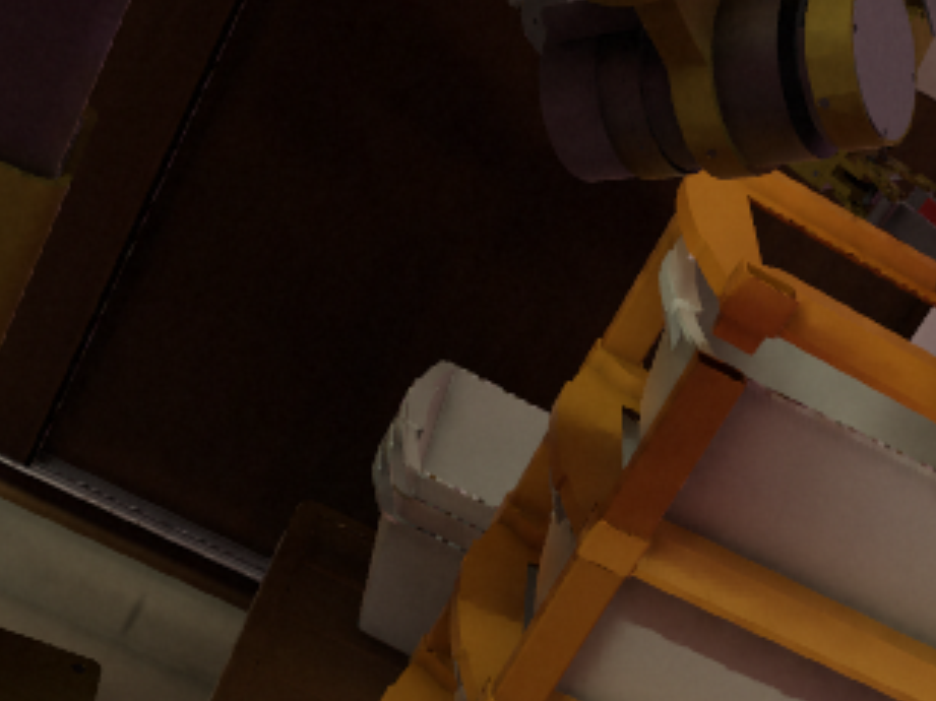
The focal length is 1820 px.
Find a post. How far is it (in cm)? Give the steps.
Location: (672, 428)
Edges: (622, 529), (724, 362)
Span in the image = √((724 − 622)² + (529 − 362)²) = 196 px
True span ≈ 11.7 cm
Depth = focal length × true span / span in the image = 1820 × 11.7 / 196 = 108.6 cm
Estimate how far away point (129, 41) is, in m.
1.75
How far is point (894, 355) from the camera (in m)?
1.05
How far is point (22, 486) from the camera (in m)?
1.97
